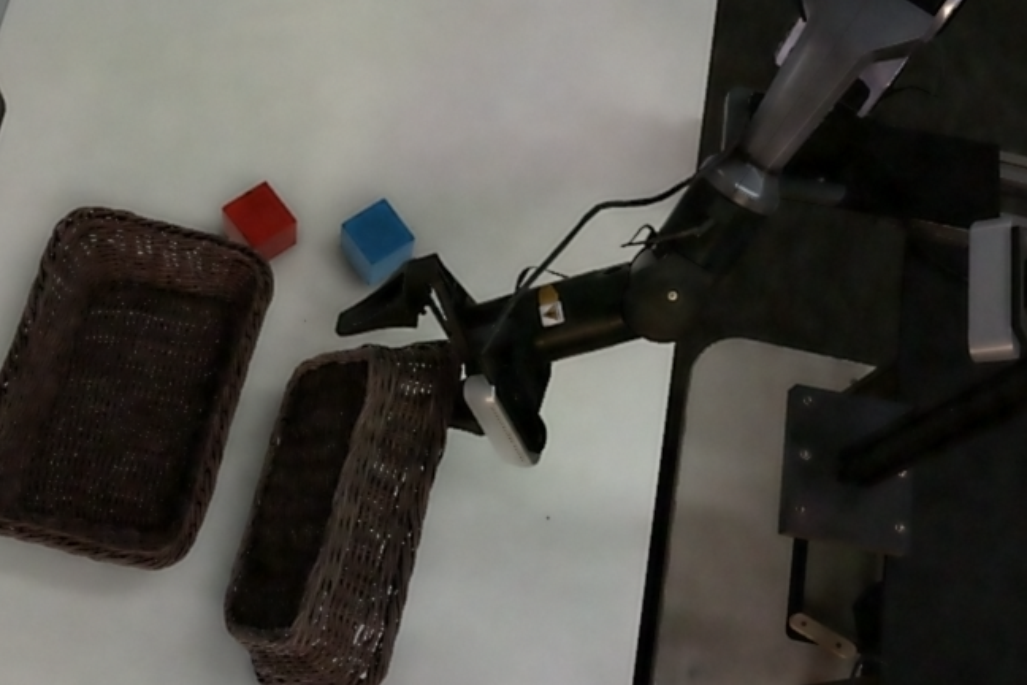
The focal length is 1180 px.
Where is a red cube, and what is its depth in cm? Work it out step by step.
Location: (260, 222)
Opposite edges: (241, 196), (280, 255)
Size in pixels = sqrt((280 - 241)**2 + (255 - 196)**2) = 71 px
Physical size ~ 6.7 cm
Depth = focal length * physical size / size in pixels = 1180 * 6.7 / 71 = 111.4 cm
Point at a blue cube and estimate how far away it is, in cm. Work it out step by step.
Location: (381, 237)
Opposite edges: (350, 260), (402, 222)
Size in pixels = sqrt((402 - 350)**2 + (260 - 222)**2) = 64 px
Physical size ~ 6.3 cm
Depth = focal length * physical size / size in pixels = 1180 * 6.3 / 64 = 116.2 cm
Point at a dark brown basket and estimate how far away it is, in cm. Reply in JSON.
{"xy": [265, 609], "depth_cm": 92.0}
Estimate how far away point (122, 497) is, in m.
1.015
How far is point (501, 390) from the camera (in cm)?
79.3
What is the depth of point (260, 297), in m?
1.030
